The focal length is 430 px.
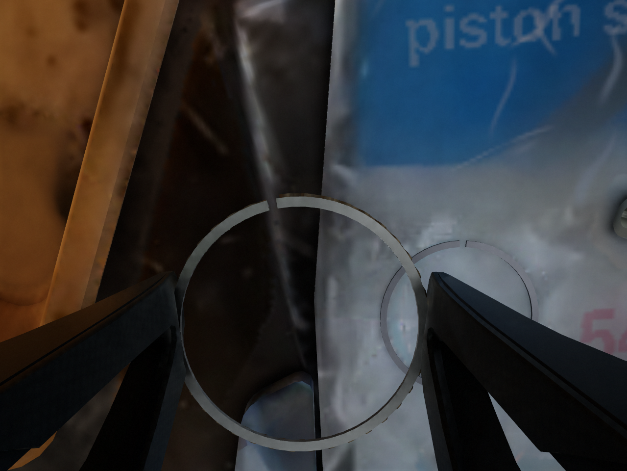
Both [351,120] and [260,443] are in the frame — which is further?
[351,120]

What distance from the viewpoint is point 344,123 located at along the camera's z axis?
13.5cm

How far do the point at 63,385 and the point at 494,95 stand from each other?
0.13 metres

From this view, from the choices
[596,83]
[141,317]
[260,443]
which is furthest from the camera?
[596,83]

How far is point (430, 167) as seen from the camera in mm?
136

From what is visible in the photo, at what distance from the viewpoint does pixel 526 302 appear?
0.14m

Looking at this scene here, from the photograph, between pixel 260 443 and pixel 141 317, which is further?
pixel 260 443

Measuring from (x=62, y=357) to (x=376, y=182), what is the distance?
4.12 inches

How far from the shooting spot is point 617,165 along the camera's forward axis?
136 millimetres

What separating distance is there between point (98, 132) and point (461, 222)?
0.11 metres

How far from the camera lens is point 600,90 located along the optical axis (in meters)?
0.13

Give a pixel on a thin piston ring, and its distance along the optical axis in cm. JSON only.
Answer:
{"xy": [359, 430], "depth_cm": 9.2}

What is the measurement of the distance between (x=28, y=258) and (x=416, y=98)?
0.14 m

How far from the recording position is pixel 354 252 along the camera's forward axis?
0.462 ft

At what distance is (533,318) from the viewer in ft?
0.47

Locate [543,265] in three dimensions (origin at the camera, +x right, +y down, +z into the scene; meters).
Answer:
(0.076, 0.010, 0.141)

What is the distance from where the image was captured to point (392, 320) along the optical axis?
14.4cm

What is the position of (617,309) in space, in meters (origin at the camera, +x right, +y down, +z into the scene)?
(0.101, 0.025, 0.142)
